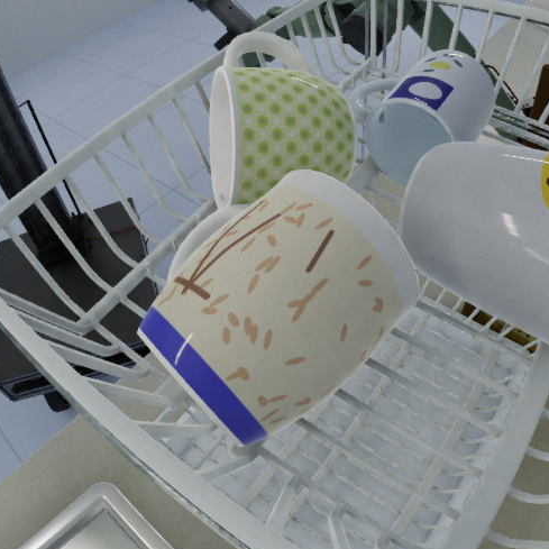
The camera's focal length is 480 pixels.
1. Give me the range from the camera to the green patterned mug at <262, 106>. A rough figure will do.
The camera is separated from the green patterned mug at <262, 106> by 22 cm.
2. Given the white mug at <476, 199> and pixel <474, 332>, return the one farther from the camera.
Between the white mug at <476, 199> and pixel <474, 332>, the object deeper in the scene is pixel <474, 332>.
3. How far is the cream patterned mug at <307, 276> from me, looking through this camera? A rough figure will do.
The camera's distance to the cream patterned mug at <307, 276> comes out to 16 cm.
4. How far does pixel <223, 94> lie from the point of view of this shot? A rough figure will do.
Looking through the camera, pixel <223, 94> is about 28 cm away.
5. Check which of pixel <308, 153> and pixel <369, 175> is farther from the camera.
Of pixel <308, 153> and pixel <369, 175>, the more distant from the viewpoint is pixel <369, 175>.
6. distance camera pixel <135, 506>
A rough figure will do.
The camera is separated from pixel <135, 506> by 50 cm.
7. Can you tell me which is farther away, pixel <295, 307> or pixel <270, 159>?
As for pixel <295, 307> and pixel <270, 159>, the farther away is pixel <270, 159>.
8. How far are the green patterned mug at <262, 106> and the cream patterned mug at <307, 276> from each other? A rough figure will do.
The real-world distance between the green patterned mug at <262, 106> and the cream patterned mug at <307, 276> is approximately 10 cm.
